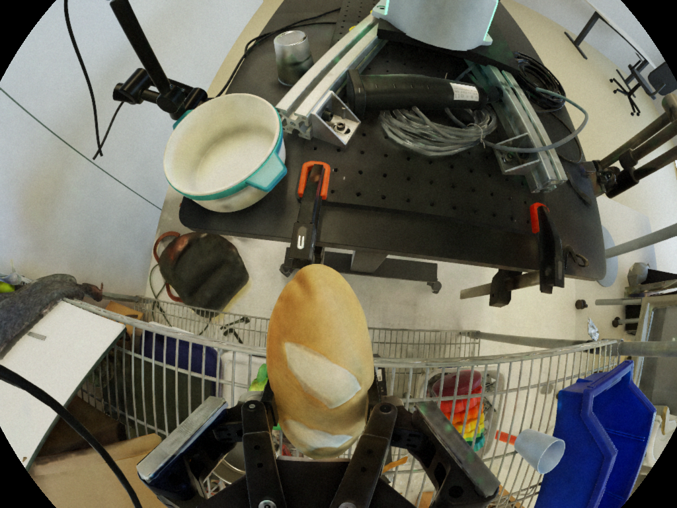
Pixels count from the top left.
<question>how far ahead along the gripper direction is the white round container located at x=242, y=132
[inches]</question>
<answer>7</answer>
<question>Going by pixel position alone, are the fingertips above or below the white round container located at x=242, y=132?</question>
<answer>below</answer>
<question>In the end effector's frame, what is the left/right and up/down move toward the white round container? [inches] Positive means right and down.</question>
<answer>[-4, -8]</answer>
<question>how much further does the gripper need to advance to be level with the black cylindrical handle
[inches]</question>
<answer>6</answer>
